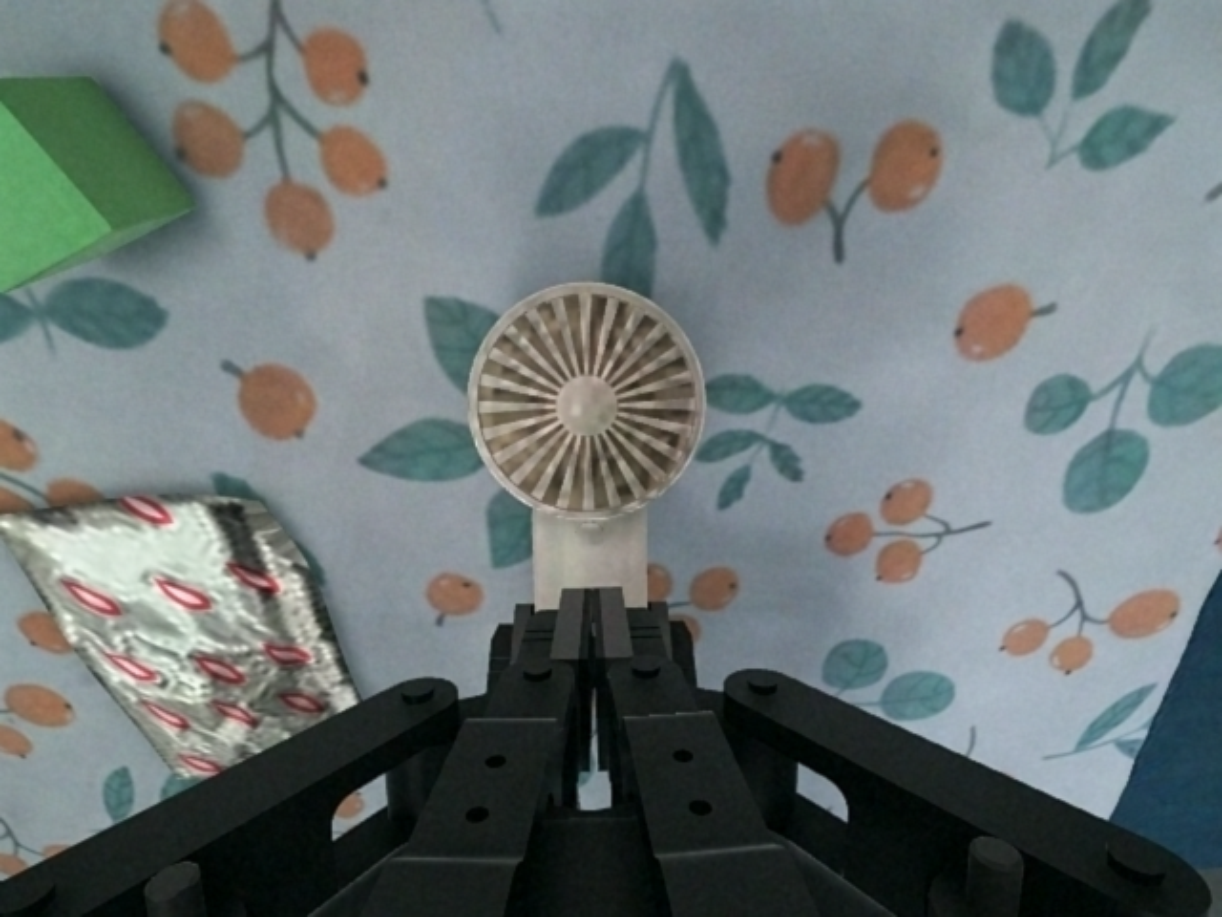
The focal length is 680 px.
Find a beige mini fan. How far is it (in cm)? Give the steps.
Location: (585, 426)
Edge pixels: (479, 451), (698, 440)
Apparent span = √((698 - 479)² + (451 - 440)²) = 219 px
Physical span ≈ 5.8 cm
Distance from the camera = focal length · physical span / apparent span = 680 · 5.8 / 219 = 18.0 cm
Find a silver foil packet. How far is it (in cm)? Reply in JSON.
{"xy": [163, 577], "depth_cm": 25.6}
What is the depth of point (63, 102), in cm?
16.6
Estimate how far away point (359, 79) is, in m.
0.182
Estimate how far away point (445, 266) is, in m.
0.207
